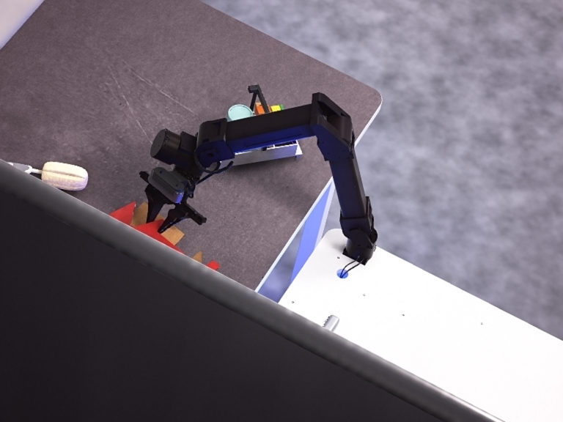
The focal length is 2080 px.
So how far away from us is the surface at (317, 297) in this picture (feet)? Round it. 14 feet
Depth estimate for the surface at (499, 256), please. Answer in feet. Round it. 18 feet
In this picture, how far from the camera is the surface at (84, 54) (feet)? Round it. 15 feet
Distance of the surface at (269, 263) from the lens (feet)? Round it. 14 feet
Give an estimate of the distance between the surface at (269, 263) and the surface at (487, 100). Answer in feet. Round it. 5 feet
